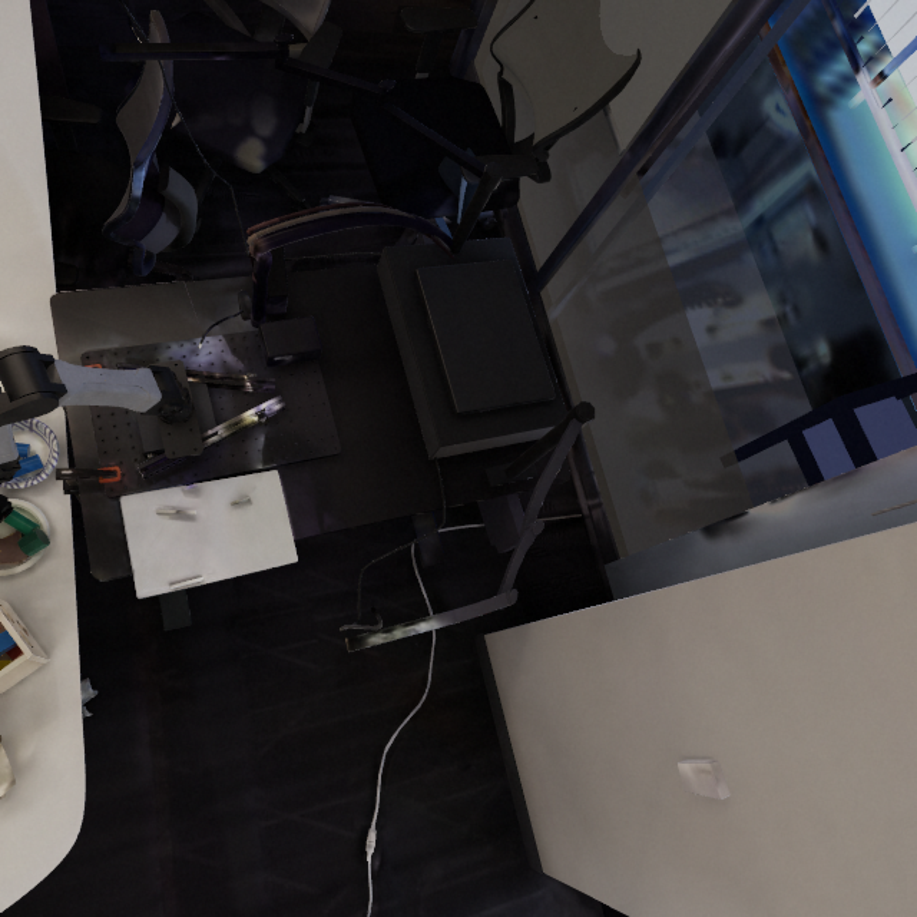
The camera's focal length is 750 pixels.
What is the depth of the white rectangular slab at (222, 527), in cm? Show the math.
True size ≈ 29.7 cm
Endpoints: (129, 548), (287, 514)
Apparent size = √((287 - 129)² + (548 - 514)²) = 162 px
Depth = focal length × true size / apparent size = 750 × 29.7 / 162 = 137.5 cm
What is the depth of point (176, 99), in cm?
229.9
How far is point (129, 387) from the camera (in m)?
1.261
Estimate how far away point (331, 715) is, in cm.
227.1
